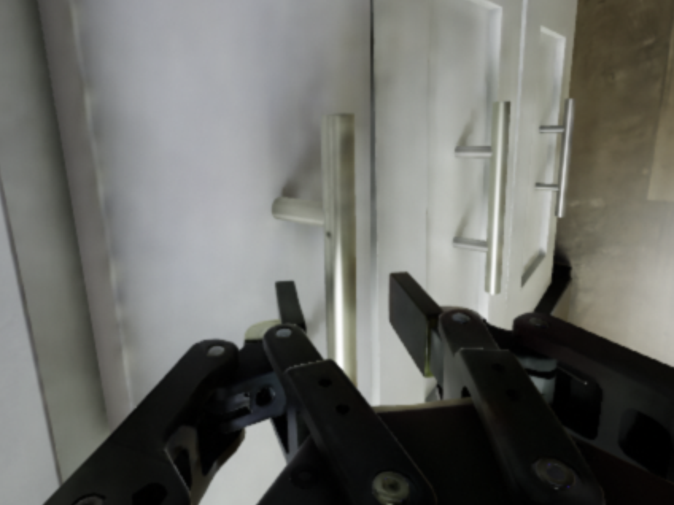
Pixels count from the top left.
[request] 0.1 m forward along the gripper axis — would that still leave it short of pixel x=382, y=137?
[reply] Nope
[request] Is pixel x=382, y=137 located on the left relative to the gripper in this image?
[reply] Nope
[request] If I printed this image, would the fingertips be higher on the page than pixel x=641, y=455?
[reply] Yep.
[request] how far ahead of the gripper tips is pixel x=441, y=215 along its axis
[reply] Looks like 16.3 cm.
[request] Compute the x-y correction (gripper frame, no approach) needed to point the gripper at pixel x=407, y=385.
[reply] Go 7.1 cm right and 11.4 cm down.
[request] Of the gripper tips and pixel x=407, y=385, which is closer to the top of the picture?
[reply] The gripper tips are nearer the top of the picture than pixel x=407, y=385.
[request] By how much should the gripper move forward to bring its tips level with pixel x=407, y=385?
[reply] Estimated 10.0 cm.
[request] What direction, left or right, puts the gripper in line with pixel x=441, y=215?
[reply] Right!
